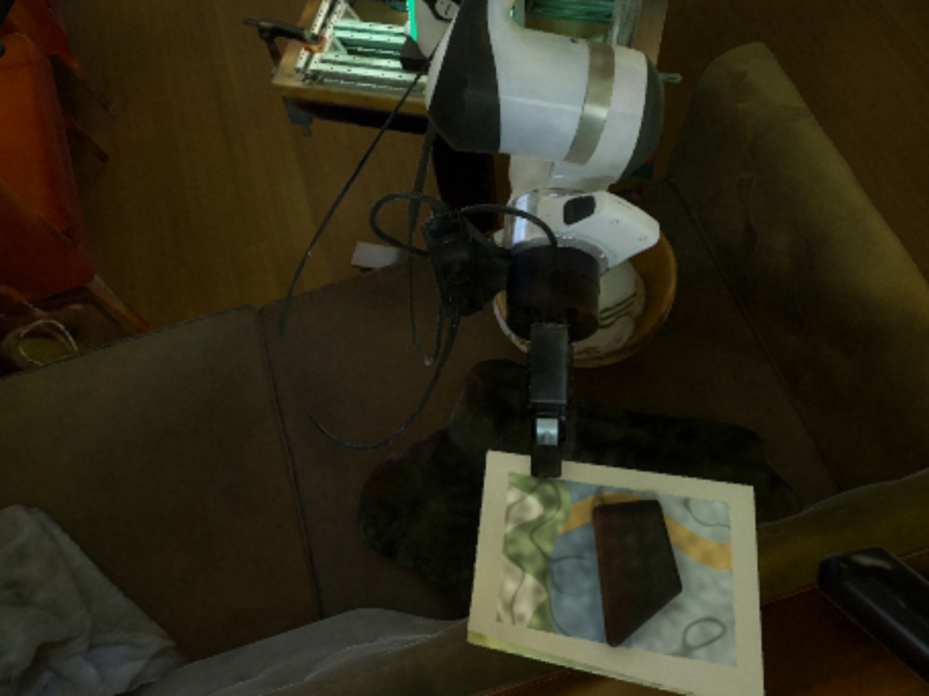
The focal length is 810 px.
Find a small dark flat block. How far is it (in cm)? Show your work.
Position in the image: (652, 576)
Edges: (631, 502), (644, 624)
Size in the image = sqrt((644 - 631)**2 + (624 - 502)**2) = 123 px
Actual size ~ 7.7 cm
Distance from the camera = focal length * actual size / size in the image = 810 * 7.7 / 123 = 50.7 cm
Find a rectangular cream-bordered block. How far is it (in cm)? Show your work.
Position in the image: (550, 601)
Edges: (476, 560), (759, 598)
Size in the image = sqrt((759 - 476)**2 + (598 - 560)**2) = 286 px
Actual size ~ 18.6 cm
Distance from the camera = focal length * actual size / size in the image = 810 * 18.6 / 286 = 52.7 cm
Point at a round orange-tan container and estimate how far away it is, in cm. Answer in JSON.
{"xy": [644, 262], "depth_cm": 133.4}
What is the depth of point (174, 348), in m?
1.451
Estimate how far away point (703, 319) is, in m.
1.365
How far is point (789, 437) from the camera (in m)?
1.265
